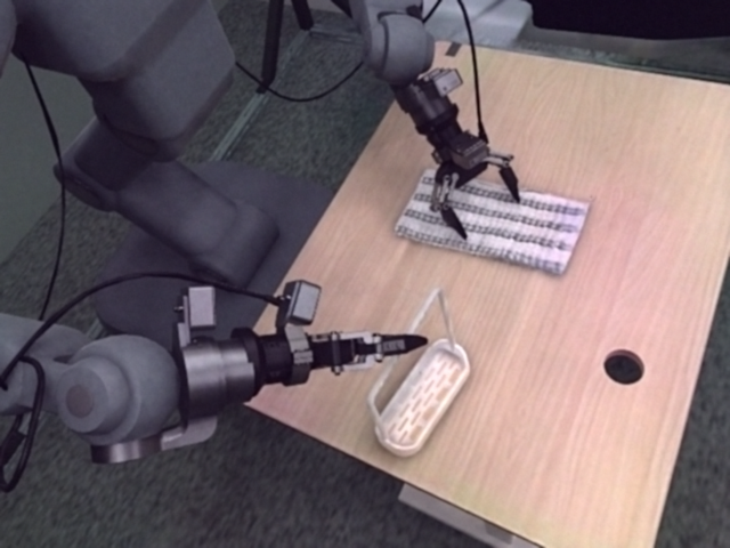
I'd like to know how much farther the point at (527,0) is than the point at (127,442) from where the camera is. Answer: About 60.8 inches further away.
In three-dimensional space, how far apart are the point at (127,442) and the point at (25,34)? Answer: 21.5 inches or so.
Is the point at (130,290) in excess of 40 inches from the lens? Write 1 for yes and 0 for no. Answer: 1
